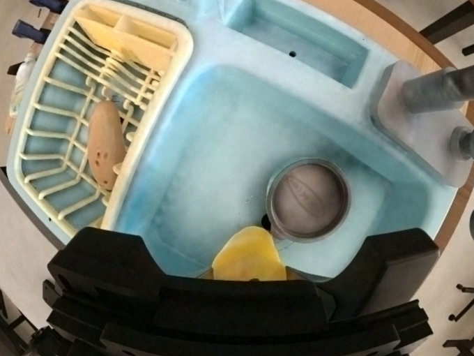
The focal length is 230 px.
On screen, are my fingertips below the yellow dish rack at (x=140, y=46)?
yes
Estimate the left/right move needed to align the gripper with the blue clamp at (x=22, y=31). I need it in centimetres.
32.7 centimetres to the left
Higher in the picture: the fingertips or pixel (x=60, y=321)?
the fingertips
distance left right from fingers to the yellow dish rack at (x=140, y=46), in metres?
0.077 metres to the left
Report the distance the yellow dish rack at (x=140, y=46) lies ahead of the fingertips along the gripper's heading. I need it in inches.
1.9 inches
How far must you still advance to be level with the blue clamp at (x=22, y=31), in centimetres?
11.8 centimetres
